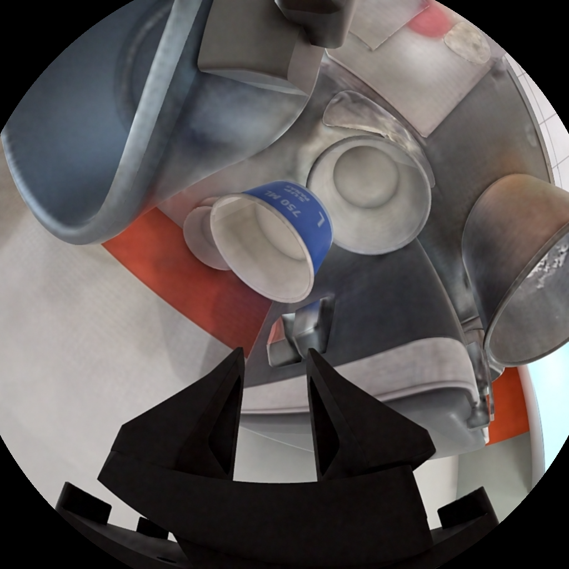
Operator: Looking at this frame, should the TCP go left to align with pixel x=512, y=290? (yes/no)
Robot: No
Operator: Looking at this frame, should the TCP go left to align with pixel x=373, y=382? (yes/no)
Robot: No
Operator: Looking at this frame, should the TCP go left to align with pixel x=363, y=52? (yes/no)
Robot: No
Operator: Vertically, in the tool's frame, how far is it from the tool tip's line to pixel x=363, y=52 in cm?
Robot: up: 31.4
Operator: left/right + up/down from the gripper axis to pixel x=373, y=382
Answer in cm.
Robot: right: 6.8 / down: 4.0
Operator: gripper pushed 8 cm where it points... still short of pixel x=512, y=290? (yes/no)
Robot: No
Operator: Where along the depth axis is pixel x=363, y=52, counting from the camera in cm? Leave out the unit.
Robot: 18.0
